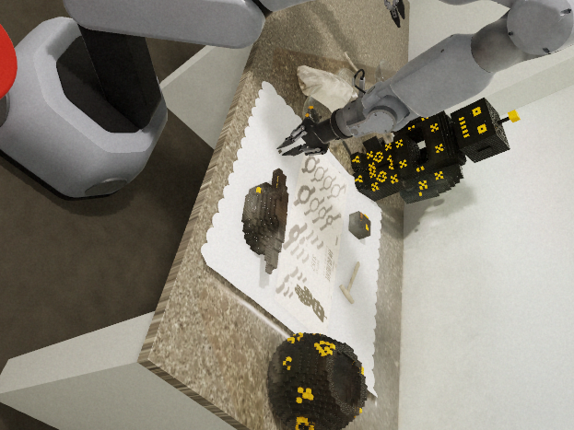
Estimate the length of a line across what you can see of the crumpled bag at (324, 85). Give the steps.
Physical span ≈ 17.2 cm
Opposite edges: (297, 78), (351, 93)
Span in pixels = √((351 - 297)² + (93 - 78)²) = 56 px
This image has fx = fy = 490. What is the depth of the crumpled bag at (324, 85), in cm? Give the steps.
Depth = focal length × physical span / span in pixels = 490 × 17.2 / 56 = 150.5 cm
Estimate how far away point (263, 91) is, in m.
1.265
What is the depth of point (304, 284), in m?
1.075
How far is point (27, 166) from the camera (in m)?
1.481
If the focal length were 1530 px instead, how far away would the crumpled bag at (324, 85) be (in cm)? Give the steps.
Depth = focal length × physical span / span in pixels = 1530 × 17.2 / 56 = 469.9 cm
